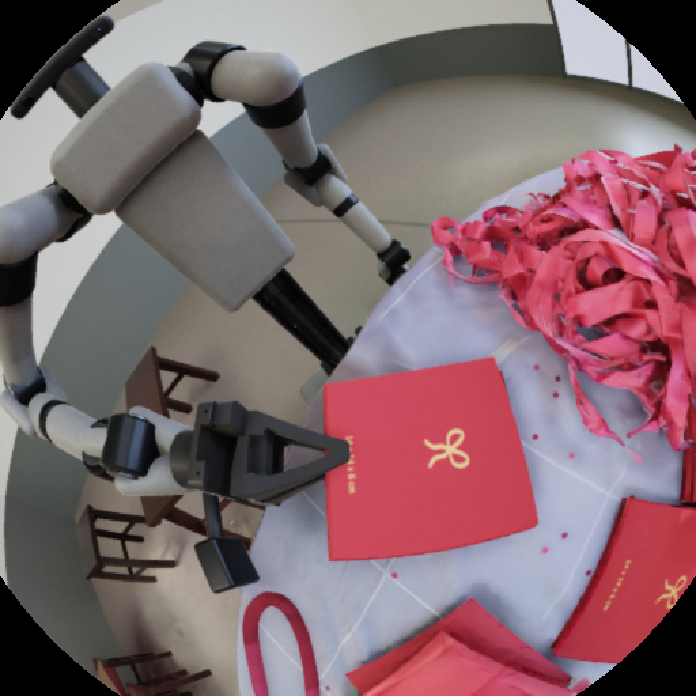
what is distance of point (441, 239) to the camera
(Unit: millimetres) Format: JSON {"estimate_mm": 336}
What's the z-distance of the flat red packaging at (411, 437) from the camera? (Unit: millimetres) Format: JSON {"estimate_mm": 192}
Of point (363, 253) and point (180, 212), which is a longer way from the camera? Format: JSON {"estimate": "point (363, 253)"}
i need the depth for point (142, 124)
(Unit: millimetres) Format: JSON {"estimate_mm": 200}
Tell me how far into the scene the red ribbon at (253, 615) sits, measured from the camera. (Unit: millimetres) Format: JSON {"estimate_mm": 201}
